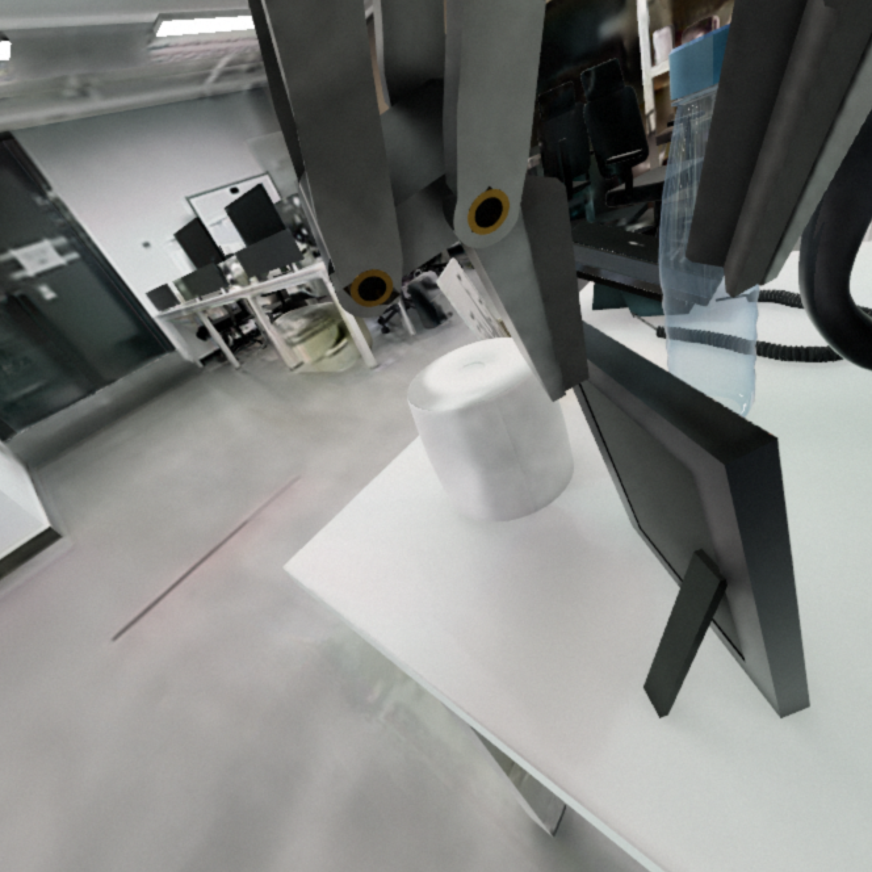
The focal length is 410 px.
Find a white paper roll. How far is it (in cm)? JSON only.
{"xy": [487, 466], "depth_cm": 27.1}
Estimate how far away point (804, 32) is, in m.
0.063
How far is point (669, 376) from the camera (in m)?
0.121
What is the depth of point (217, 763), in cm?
103.0
